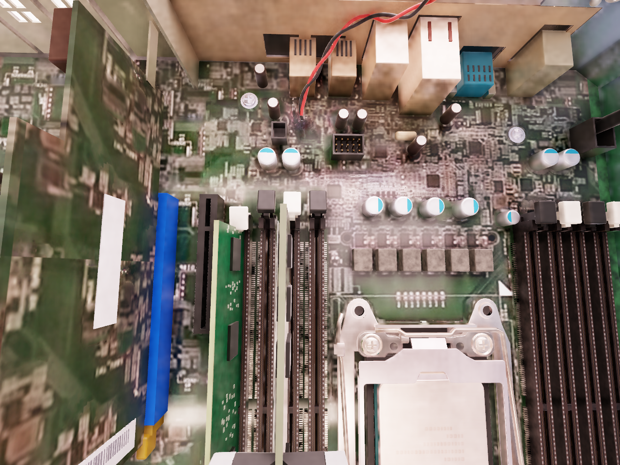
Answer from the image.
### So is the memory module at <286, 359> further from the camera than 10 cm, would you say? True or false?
False.

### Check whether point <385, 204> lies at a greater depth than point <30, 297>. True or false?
True.

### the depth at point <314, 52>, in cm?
13.3 cm.

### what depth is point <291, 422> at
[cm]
12.8 cm.

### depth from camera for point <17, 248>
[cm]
6.8 cm.

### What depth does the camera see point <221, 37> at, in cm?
13.2 cm.

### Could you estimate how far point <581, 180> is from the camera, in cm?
14.6 cm.

